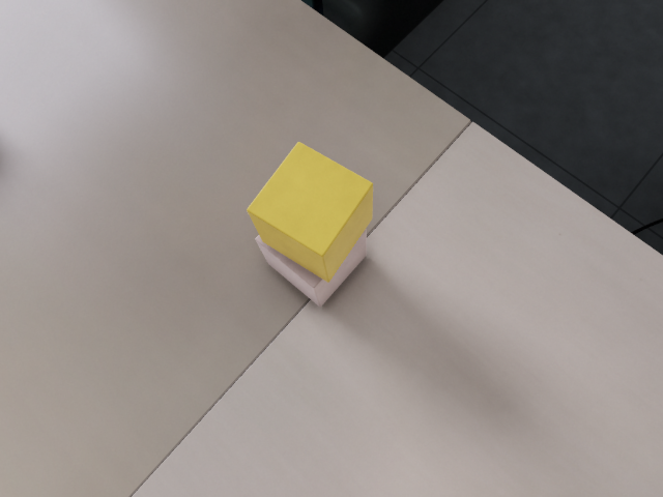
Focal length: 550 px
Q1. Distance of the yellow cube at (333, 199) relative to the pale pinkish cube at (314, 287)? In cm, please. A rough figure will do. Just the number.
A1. 8

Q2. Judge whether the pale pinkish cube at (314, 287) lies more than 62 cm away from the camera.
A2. no

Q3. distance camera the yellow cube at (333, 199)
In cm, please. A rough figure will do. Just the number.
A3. 36

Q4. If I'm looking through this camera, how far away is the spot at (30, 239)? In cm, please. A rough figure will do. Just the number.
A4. 49

